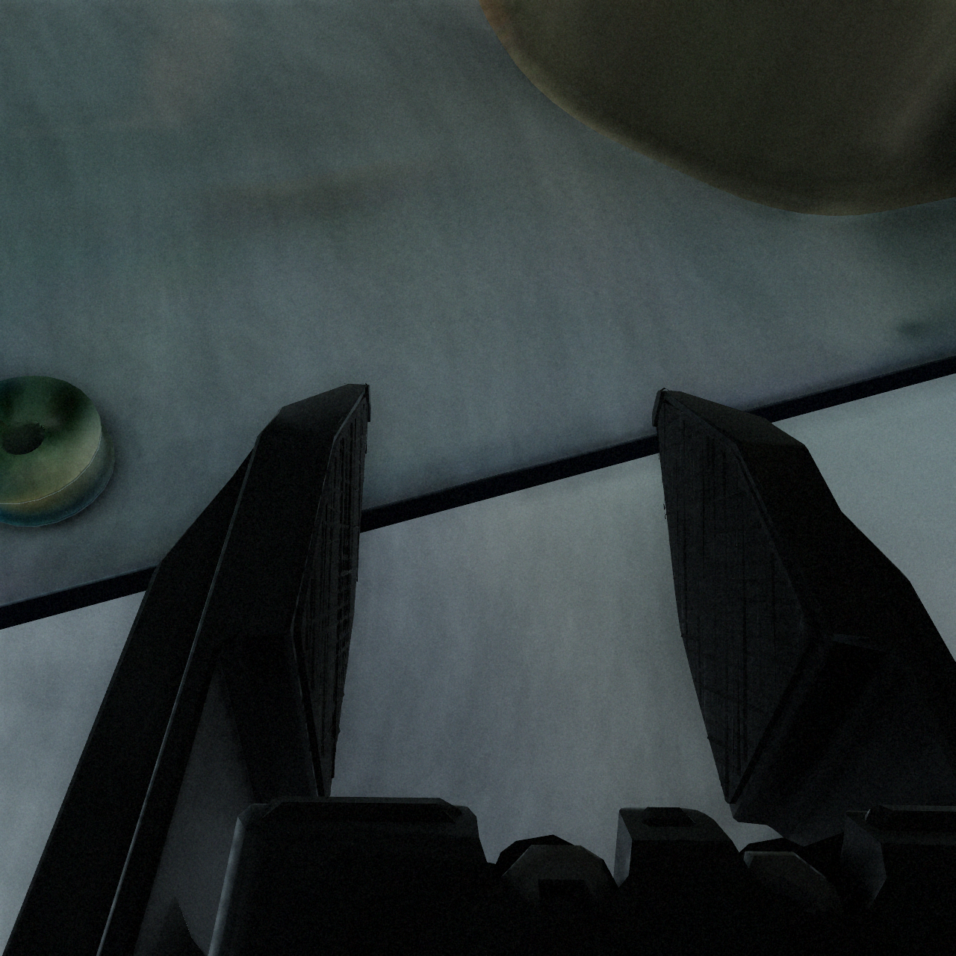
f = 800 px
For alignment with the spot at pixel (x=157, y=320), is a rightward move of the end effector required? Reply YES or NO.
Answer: NO
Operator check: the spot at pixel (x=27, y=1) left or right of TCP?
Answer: left
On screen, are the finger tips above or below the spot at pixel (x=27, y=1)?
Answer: below
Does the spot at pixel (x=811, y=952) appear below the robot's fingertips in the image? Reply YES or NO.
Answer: YES
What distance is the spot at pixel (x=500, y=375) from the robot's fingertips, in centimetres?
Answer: about 3.1cm
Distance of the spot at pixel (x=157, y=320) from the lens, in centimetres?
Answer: about 13.4cm
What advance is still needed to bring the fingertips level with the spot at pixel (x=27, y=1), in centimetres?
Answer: about 10.1cm
